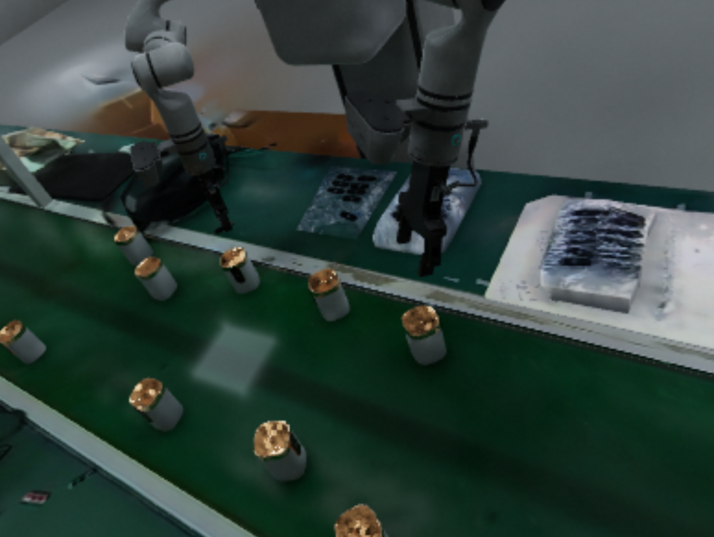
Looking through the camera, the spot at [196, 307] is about 1021 mm away.
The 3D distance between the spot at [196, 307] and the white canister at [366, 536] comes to 564 mm.
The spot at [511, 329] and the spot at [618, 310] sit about 142 mm from each other.
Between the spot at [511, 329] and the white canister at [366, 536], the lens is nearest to the white canister at [366, 536].
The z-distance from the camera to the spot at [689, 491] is 639 mm.
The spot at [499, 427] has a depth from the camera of 733 mm.
